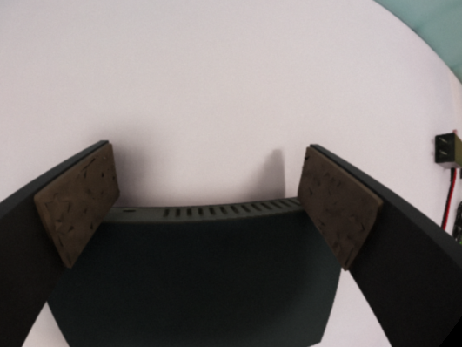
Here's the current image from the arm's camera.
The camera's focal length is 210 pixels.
**Question:** how far left right up down to get on the spot at pixel (441, 145)
Roughly is fine.
**Answer:** right: 24 centimeters, then up: 0 centimeters

**Question:** Give me the range from the camera to the small black power adapter located at (442, 157). Roughly is fine.
**Answer:** 12 centimeters

**Question:** fingertips to the spot at pixel (441, 145), forward component along the approach axis only? Roughly is fine.
**Answer:** 4 centimeters

**Question:** Is the small black power adapter located at (442, 157) left or right of the gripper, and by how much? Roughly is fine.
**Answer:** right: 24 centimeters

